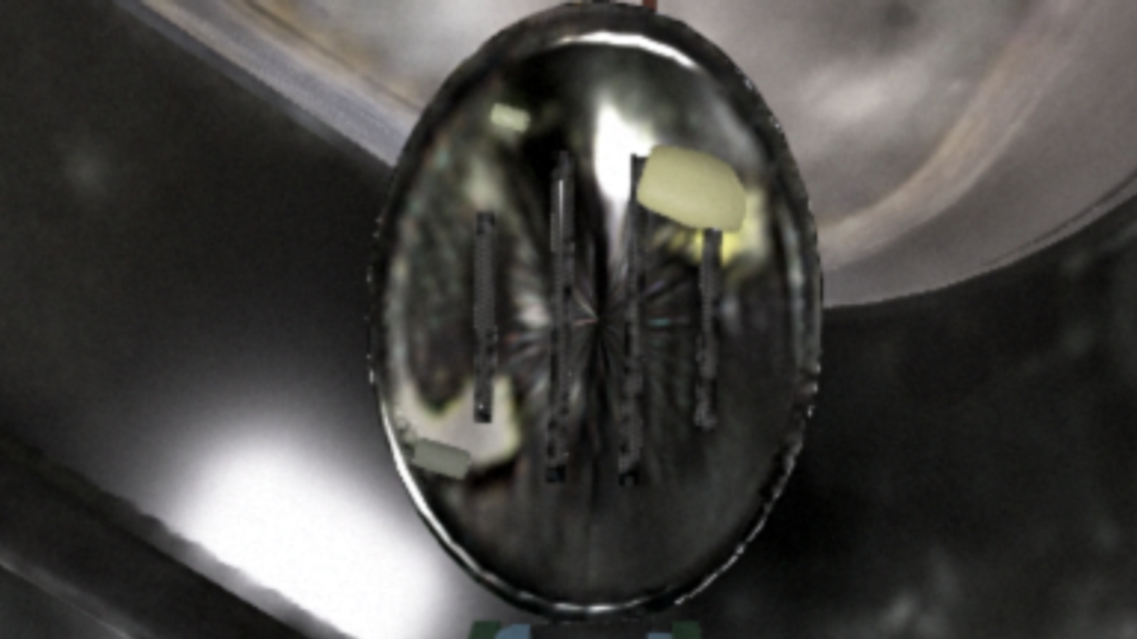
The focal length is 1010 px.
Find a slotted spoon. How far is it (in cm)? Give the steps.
Position in the image: (635, 244)
Edge pixels: (382, 426), (804, 426)
Apparent size = 804 − 382 = 422 px
Actual size ≈ 5.5 cm
Depth = focal length × actual size / apparent size = 1010 × 5.5 / 422 = 13.2 cm
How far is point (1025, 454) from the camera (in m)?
0.173
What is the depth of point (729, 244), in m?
0.132
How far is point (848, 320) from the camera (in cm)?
16.9
